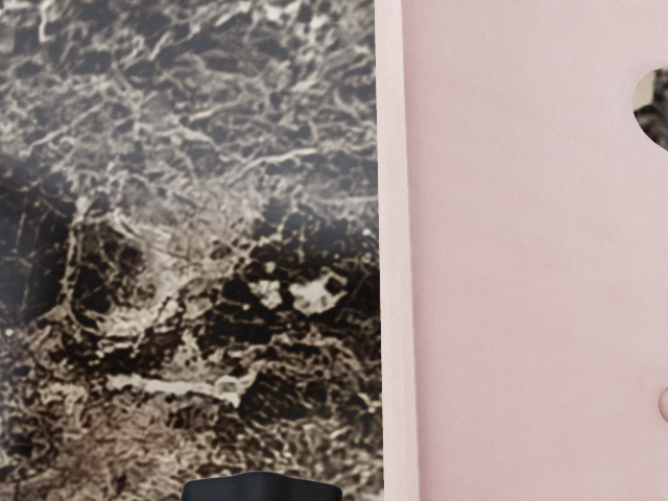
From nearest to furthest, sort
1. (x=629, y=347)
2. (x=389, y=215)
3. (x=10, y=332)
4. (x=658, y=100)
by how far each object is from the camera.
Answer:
(x=389, y=215) < (x=629, y=347) < (x=658, y=100) < (x=10, y=332)

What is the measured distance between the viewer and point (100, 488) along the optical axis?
0.215m

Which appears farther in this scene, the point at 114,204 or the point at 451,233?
the point at 114,204

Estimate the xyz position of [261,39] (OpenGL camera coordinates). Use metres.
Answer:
(-0.023, 0.068, -0.237)

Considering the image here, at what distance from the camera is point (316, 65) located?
0.231 metres

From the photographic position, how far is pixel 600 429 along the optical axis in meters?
0.112

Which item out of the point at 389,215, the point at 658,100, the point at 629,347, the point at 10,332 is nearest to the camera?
the point at 389,215

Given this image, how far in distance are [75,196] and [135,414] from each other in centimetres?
7.3

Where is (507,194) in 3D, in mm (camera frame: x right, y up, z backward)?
(30, 10, -126)

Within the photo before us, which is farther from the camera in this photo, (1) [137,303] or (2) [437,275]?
(1) [137,303]

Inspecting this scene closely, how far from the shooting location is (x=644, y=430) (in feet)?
0.368

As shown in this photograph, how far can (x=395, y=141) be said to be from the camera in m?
0.085

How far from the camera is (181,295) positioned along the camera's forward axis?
8.79 inches

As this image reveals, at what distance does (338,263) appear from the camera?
0.217m

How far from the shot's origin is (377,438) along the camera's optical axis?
0.204m

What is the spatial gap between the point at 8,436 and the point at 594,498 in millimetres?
181

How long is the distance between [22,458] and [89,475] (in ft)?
0.074

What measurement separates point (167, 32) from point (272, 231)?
0.259 ft

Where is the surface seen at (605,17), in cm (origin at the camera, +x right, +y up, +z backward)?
(5.3, 4.5, -14.2)

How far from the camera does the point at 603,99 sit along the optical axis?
0.442 feet

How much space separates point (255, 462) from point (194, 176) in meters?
0.089

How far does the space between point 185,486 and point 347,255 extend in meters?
0.082

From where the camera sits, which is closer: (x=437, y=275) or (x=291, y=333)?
(x=437, y=275)
